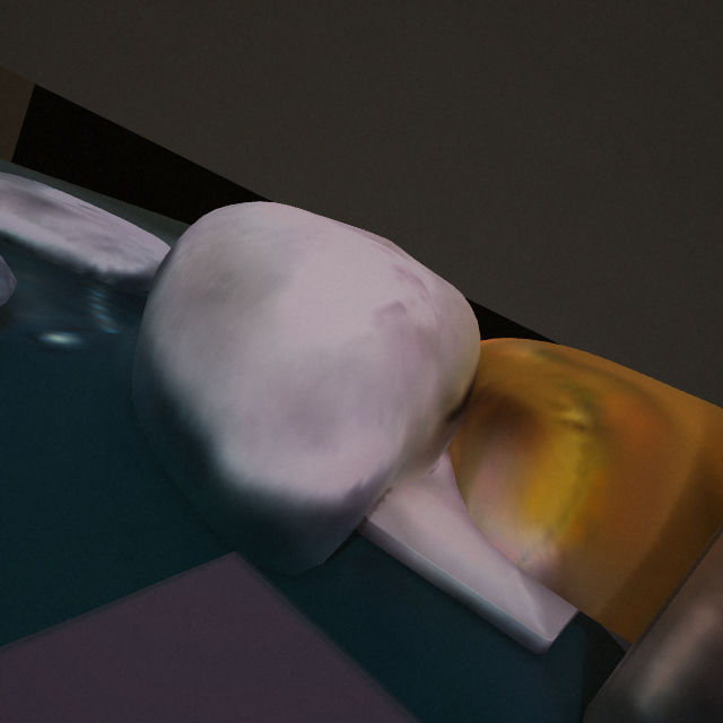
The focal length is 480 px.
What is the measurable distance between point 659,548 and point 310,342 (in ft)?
0.630

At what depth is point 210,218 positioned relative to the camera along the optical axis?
0.934 ft

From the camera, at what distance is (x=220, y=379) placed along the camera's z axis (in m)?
0.189

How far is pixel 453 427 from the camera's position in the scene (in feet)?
0.989

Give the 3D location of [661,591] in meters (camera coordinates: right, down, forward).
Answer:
(0.142, 0.109, 0.228)

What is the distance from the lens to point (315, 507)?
0.171 m

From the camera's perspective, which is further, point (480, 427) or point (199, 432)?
point (480, 427)

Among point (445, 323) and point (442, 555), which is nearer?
point (442, 555)

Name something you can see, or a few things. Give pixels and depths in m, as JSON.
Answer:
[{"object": "white rectangular block", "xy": [424, 524], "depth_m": 0.256}, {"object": "white bag", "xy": [333, 365], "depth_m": 0.173}]

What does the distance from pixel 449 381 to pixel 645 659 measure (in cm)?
15.0

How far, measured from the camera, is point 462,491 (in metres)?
0.315

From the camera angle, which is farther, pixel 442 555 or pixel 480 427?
pixel 480 427

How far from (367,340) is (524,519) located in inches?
5.77

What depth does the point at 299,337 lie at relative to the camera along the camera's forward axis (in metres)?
0.180

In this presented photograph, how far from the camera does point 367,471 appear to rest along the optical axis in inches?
7.05

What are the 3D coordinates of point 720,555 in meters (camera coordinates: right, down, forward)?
(0.118, 0.064, 0.158)

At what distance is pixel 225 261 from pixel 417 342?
0.314 ft

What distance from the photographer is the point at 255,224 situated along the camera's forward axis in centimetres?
23.6
